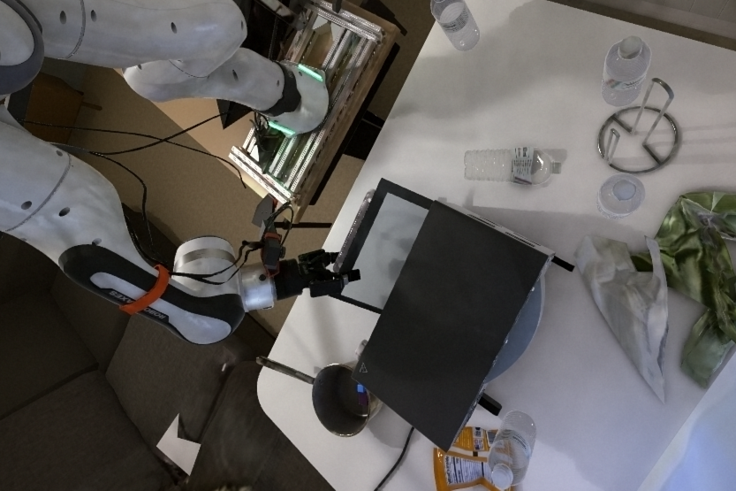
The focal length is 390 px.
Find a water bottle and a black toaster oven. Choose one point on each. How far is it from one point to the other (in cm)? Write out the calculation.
Water bottle: at (509, 451), depth ≈ 61.4 cm
Black toaster oven: at (421, 257), depth ≈ 65.8 cm
Offset across the image ≈ 33.2 cm
Depth offset = 65.8 - 61.4 = 4.4 cm
Straight-line distance = √(offset across the image² + depth offset²) = √(33.2² + 4.4²) = 33.5 cm
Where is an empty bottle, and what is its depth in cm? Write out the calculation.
Position in the image: (533, 171)
Edge pixels: (464, 166), (561, 166)
Size in the image = 561 - 464 = 97 px
Physical size ≈ 18.4 cm
Distance from the camera = focal length × physical size / size in the image = 390 × 18.4 / 97 = 74.0 cm
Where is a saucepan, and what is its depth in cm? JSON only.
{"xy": [332, 410], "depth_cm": 90.1}
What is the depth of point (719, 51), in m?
0.667
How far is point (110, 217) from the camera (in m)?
0.477
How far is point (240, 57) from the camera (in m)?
0.761
